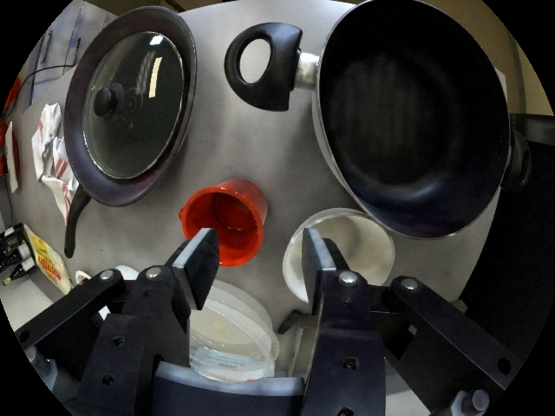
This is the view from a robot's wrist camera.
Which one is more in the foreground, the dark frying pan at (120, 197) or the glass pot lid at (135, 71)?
The glass pot lid
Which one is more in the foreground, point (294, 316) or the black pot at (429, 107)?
The black pot at (429, 107)
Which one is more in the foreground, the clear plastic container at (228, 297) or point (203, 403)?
Point (203, 403)
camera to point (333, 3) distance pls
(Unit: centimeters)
About 16.8 centimeters
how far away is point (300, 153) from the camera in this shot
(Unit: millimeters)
About 247 millimeters
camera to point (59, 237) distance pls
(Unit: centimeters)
About 37.0 centimeters
